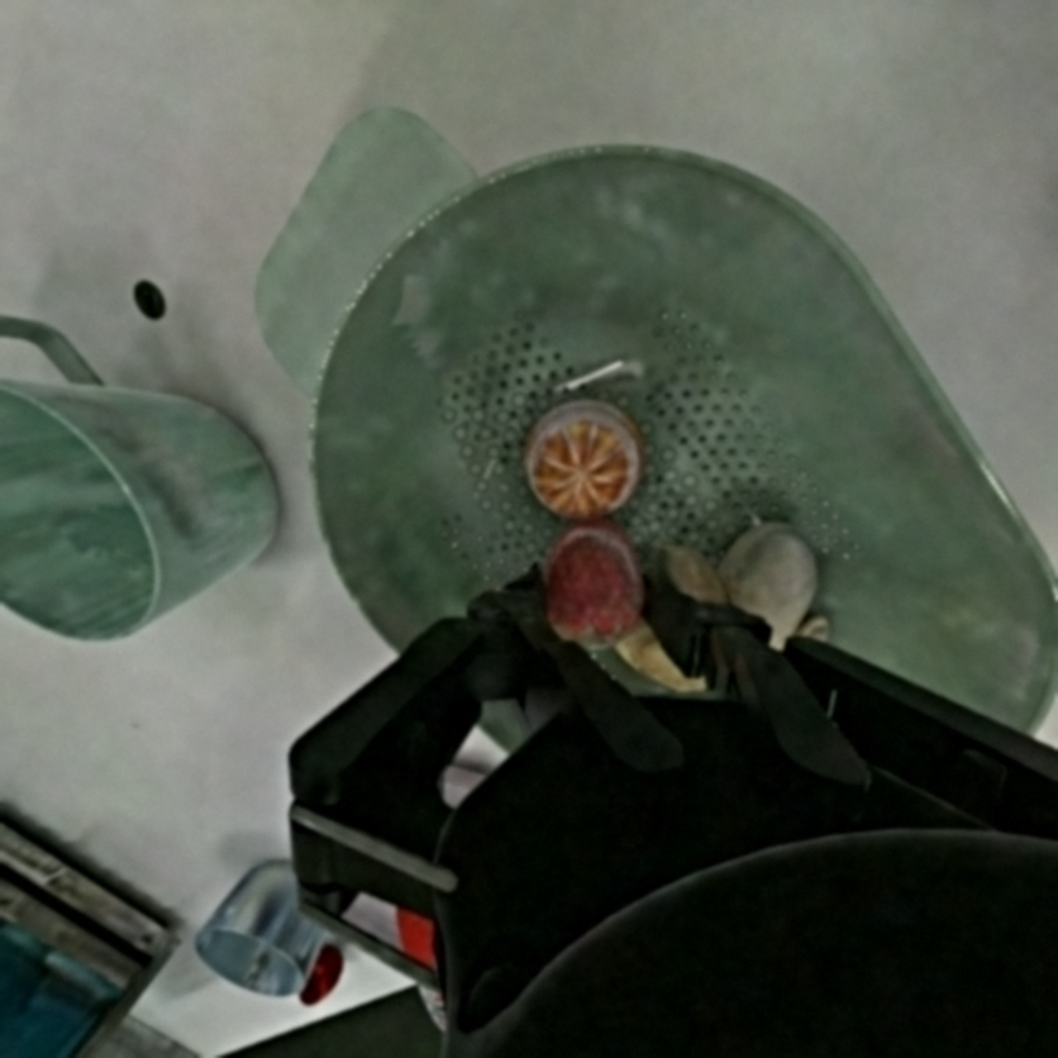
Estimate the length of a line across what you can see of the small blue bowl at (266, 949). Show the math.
Real size ~ 10.6 cm
Edges: (224, 897), (312, 966)
Apparent size = sqrt((312 - 224)**2 + (966 - 897)**2) = 112 px
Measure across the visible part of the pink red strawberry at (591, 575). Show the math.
Real size ~ 5.9 cm
Edges: (583, 519), (602, 647)
Apparent size = sqrt((602 - 583)**2 + (647 - 519)**2) = 129 px
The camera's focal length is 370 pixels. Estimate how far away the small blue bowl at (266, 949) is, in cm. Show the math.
Distance = focal length * real size / apparent size = 370 * 10.6 / 112 = 35.0 cm
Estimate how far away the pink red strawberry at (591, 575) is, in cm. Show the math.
Distance = focal length * real size / apparent size = 370 * 5.9 / 129 = 16.9 cm
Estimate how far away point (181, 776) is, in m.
0.35
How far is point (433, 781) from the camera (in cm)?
6.3
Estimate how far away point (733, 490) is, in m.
0.19
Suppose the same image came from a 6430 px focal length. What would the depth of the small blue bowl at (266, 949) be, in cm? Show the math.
Distance = focal length * real size / apparent size = 6430 * 10.6 / 112 = 608.6 cm
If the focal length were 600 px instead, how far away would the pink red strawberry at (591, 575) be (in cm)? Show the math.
Distance = focal length * real size / apparent size = 600 * 5.9 / 129 = 27.4 cm
